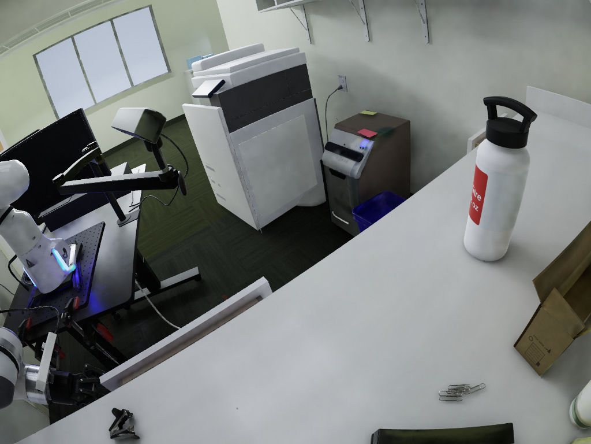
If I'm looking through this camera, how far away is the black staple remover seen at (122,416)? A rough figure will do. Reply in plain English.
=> Around 34 centimeters.
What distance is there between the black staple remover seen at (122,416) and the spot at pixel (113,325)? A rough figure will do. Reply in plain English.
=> ~163 centimeters
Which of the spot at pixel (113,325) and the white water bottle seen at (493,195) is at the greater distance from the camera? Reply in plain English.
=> The spot at pixel (113,325), I'd say.
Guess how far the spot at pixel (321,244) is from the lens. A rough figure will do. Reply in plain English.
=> It's 190 centimeters away.
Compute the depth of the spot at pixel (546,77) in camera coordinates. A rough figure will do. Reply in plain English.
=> It's roughly 88 centimeters from the lens.
